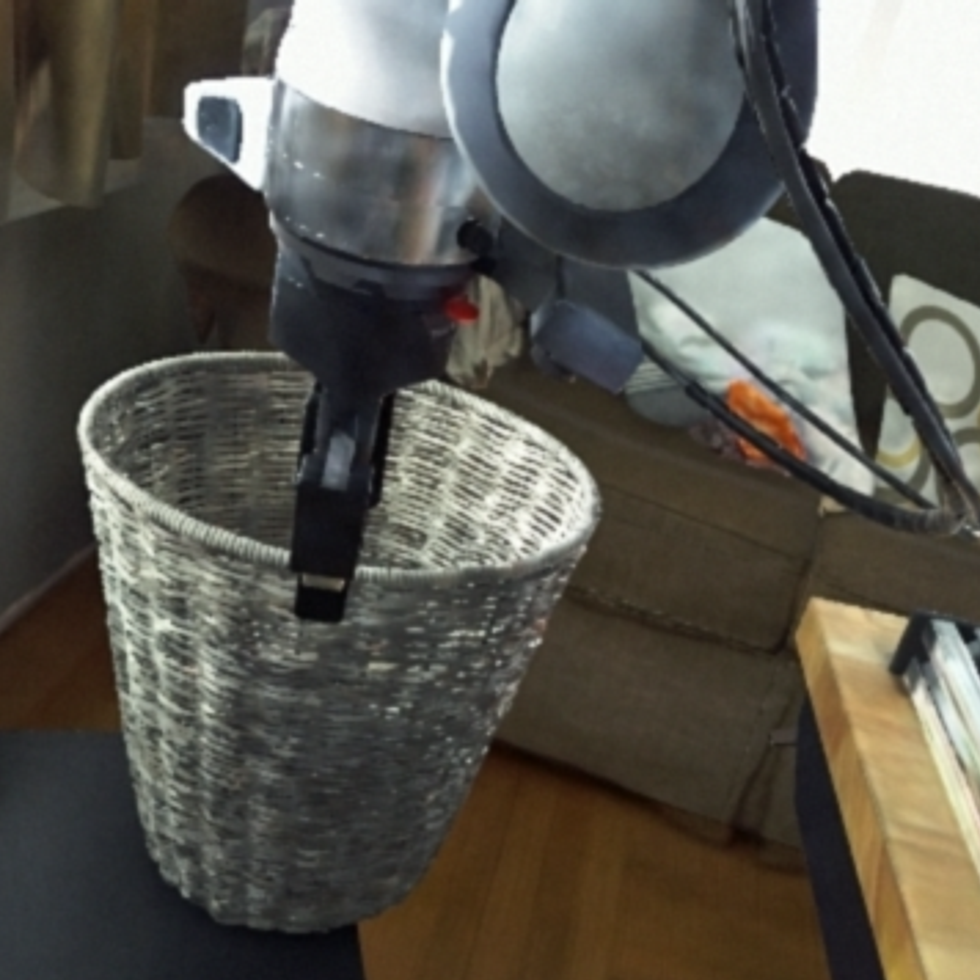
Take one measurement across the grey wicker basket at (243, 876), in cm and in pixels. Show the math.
True span ≈ 23.9 cm
Edges: (115, 665), (558, 597)
Apparent span = √((558 − 115)² + (665 − 597)²) = 448 px
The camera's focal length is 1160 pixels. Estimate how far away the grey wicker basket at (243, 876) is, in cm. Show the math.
Distance from the camera = focal length × true span / apparent span = 1160 × 23.9 / 448 = 61.9 cm
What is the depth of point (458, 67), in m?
0.300
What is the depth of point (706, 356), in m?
1.579
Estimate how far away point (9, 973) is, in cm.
62.7
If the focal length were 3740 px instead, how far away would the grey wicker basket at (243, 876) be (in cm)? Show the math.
Distance from the camera = focal length × true span / apparent span = 3740 × 23.9 / 448 = 199.5 cm
